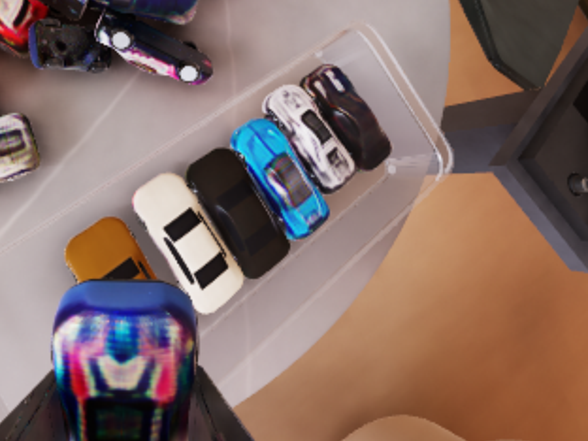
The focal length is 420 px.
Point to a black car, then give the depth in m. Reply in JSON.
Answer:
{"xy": [330, 83], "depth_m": 0.263}

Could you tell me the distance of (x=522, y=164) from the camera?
0.368 meters

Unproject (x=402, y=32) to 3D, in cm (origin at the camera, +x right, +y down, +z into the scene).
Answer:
(7.0, -13.8, 31.6)

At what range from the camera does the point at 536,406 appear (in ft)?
3.360

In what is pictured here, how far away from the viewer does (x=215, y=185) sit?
22.3 centimetres

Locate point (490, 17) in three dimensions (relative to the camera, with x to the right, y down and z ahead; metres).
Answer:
(0.046, -0.054, 0.119)

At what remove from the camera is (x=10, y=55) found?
0.556ft

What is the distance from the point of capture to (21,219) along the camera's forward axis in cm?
18.3

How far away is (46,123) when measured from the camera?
7.25 inches

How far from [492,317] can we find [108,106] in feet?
2.911

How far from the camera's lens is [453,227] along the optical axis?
3.040ft

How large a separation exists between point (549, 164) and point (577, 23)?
3.279ft

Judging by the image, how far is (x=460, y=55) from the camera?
0.946m
